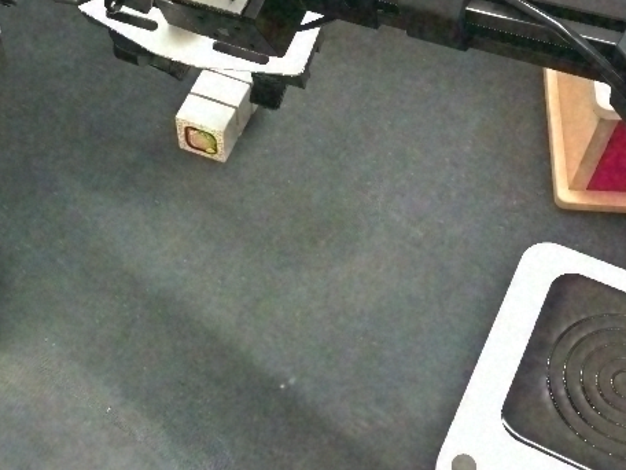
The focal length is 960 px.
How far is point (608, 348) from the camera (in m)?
0.543
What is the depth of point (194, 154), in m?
0.678
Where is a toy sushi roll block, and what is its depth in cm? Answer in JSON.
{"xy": [194, 128], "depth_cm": 65.2}
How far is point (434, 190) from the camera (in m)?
0.647
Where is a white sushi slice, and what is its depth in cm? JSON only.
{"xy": [240, 91], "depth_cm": 65.7}
